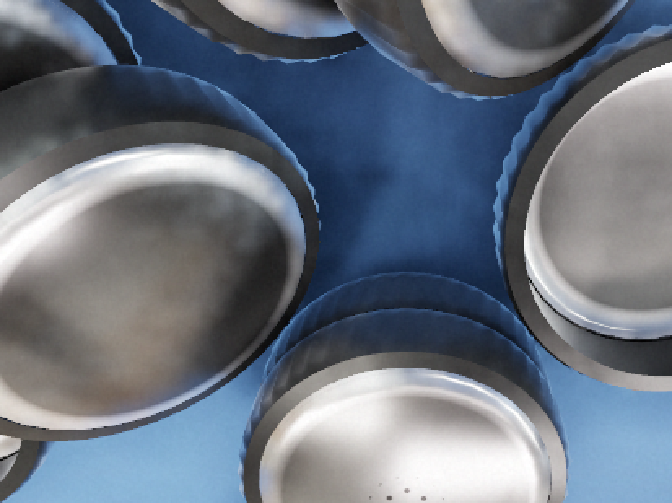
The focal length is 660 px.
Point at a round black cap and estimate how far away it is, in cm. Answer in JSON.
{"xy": [456, 477], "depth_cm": 10.7}
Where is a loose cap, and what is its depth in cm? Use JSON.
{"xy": [160, 295], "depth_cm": 8.8}
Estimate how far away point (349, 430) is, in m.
0.103
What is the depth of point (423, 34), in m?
0.070
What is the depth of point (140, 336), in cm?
9.0
